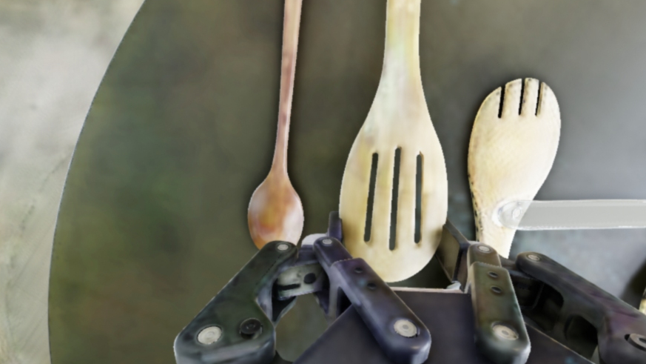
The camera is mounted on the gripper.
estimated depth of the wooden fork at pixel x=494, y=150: 19.4 cm
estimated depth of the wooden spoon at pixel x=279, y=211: 19.8 cm
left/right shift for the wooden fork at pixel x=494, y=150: right 8.0 cm
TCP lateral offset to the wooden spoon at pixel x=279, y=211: left 7.2 cm
